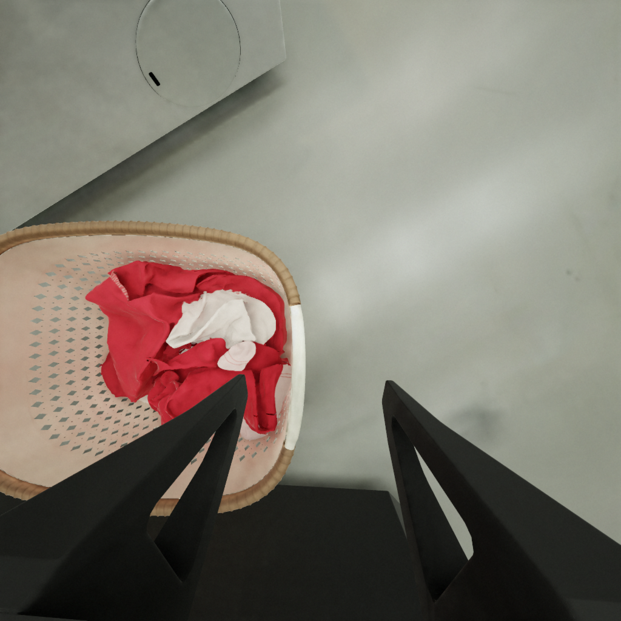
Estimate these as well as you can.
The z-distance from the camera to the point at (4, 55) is 7in.
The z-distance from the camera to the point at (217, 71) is 11in.
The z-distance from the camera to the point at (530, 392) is 13in.
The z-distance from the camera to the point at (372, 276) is 13in.
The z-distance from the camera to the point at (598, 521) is 13in.
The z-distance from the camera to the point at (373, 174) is 13in.
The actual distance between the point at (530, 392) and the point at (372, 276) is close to 11in.
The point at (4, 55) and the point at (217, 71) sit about 7in from each other.
